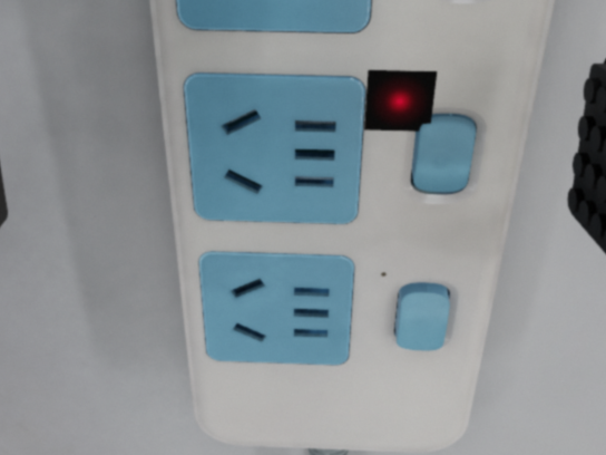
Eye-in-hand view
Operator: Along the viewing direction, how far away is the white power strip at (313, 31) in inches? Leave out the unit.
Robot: 5.3
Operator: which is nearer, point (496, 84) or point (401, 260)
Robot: point (496, 84)
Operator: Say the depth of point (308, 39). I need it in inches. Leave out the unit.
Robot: 5.3
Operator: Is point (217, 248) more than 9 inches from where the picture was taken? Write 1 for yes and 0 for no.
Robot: 0
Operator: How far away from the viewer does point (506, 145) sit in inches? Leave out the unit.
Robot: 5.7
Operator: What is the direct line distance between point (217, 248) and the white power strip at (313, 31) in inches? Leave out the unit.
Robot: 2.1
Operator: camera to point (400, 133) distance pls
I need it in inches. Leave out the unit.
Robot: 5.7
